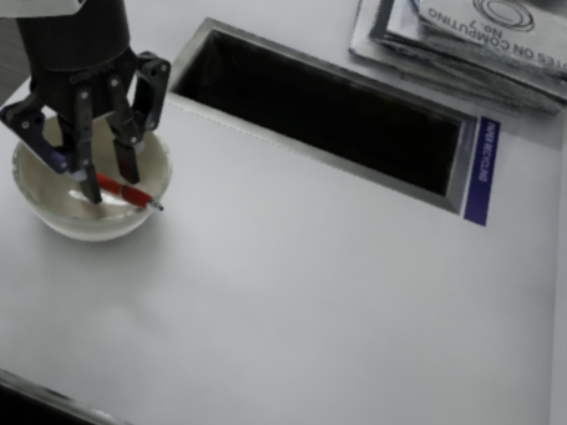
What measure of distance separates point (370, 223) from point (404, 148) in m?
0.214

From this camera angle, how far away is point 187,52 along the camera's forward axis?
0.742m

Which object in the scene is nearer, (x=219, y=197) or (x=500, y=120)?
(x=219, y=197)

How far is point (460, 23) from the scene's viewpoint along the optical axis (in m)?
0.754

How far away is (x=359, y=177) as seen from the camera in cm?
67.8

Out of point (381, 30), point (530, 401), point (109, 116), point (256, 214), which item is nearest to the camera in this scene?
point (109, 116)

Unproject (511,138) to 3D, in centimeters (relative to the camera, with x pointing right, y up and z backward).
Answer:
(26.7, 8.6, -77.0)

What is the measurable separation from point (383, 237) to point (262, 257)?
0.127 meters

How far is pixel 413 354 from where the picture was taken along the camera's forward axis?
559 mm

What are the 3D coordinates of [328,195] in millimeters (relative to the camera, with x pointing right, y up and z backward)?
(45, 18, -653)

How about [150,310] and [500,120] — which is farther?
[500,120]

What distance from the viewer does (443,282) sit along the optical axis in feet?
2.019

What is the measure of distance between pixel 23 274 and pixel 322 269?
0.261 metres

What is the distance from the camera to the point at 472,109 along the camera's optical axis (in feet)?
2.593

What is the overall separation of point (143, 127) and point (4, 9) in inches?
7.09

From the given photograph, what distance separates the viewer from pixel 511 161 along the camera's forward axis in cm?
74.5

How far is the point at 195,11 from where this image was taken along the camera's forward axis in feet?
2.605

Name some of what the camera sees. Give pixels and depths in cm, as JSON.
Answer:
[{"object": "red pen", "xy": [145, 201], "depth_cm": 49.8}, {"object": "magazine", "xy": [487, 51], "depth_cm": 74.3}]
